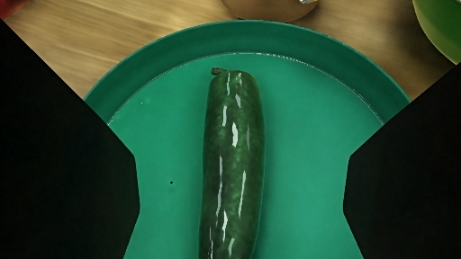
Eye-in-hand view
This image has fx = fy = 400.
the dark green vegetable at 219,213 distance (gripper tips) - 100 mm.
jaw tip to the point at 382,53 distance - 207 mm.
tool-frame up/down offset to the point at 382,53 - Down 16 mm.
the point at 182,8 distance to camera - 278 mm.
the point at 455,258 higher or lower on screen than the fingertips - Lower.
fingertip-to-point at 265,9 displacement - Right 20 mm / up 8 mm / forward 200 mm.
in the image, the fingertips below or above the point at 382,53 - Below.
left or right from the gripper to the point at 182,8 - Left.
